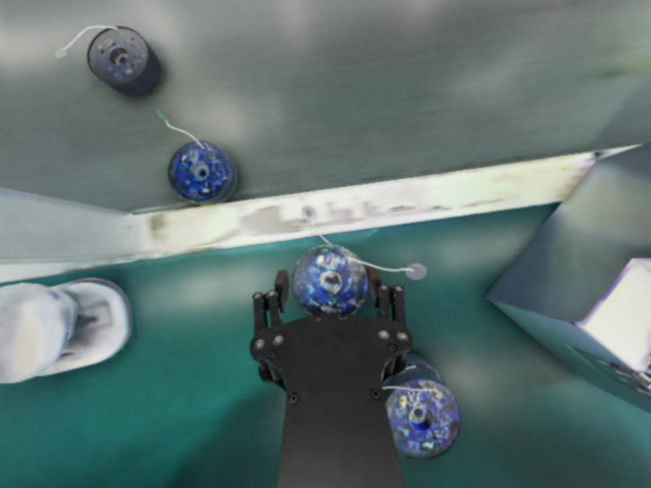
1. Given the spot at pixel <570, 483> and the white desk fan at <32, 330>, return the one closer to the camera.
Should be the white desk fan at <32, 330>.
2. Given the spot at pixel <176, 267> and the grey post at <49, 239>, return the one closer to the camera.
Should be the grey post at <49, 239>.
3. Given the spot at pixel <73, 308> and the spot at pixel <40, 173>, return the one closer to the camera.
Should be the spot at pixel <73, 308>.
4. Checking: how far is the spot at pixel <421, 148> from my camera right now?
226 mm or so.
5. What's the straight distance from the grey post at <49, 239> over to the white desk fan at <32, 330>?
Somewhere around 87 mm.
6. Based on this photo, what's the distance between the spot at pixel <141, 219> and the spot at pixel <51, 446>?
I get 247 mm.
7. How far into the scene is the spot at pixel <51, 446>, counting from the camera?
Roughly 201 mm.
